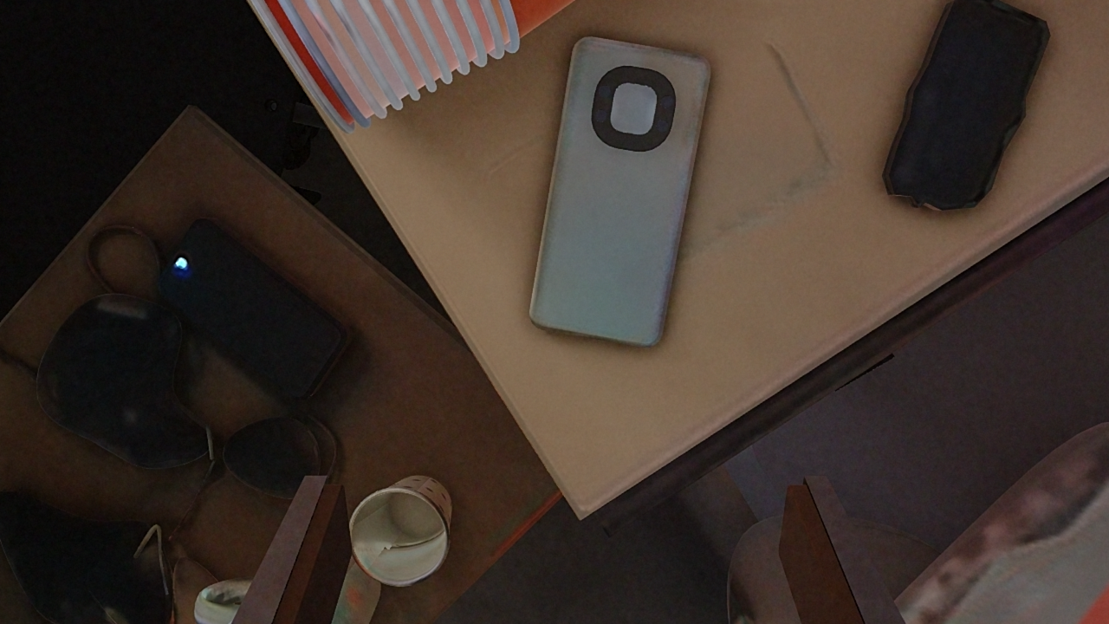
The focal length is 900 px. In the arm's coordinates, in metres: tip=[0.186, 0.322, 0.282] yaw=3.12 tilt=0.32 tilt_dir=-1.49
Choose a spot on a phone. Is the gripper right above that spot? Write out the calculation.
Phone: at (654, 93)
Spot straight below the gripper: (580, 291)
Error right in the image ~ 0.040 m
Error up in the image ~ 0.107 m
Image right, in the arm's axes = (cos(yaw), sin(yaw)) = (cos(3.12), sin(3.12)) = (-1.000, 0.022)
Image up, in the arm's axes = (-sin(yaw), cos(yaw)) = (-0.022, -1.000)
Move = error right * image right + error up * image up = 0.040 * (-1.000, 0.022) + 0.107 * (-0.022, -1.000) = (-0.042, -0.106) m
Target = tip + move = (0.186, 0.322) + (-0.042, -0.106) = (0.144, 0.216) m
Distance to move = sqrt((-0.042)**2 + (-0.106)**2) = 0.114 m
Lined up (within 0.02 m)? 0.114 >= 0.02, so no
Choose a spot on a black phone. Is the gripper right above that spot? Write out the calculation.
Black phone: at (954, 159)
Spot straight below the gripper: (580, 291)
Error right in the image ~ 0.198 m
Error up in the image ~ 0.071 m
Image right, in the arm's axes = (cos(yaw), sin(yaw)) = (cos(3.12), sin(3.12)) = (-1.000, 0.022)
Image up, in the arm's axes = (-sin(yaw), cos(yaw)) = (-0.022, -1.000)
Move = error right * image right + error up * image up = 0.198 * (-1.000, 0.022) + 0.071 * (-0.022, -1.000) = (-0.200, -0.067) m
Target = tip + move = (0.186, 0.322) + (-0.200, -0.067) = (-0.014, 0.255) m
Distance to move = sqrt((-0.200)**2 + (-0.067)**2) = 0.211 m
Lined up (within 0.02 m)? 0.211 >= 0.02, so no
